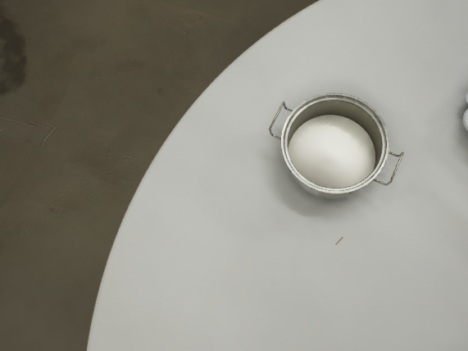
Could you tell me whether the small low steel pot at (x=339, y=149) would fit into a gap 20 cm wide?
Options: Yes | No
Yes
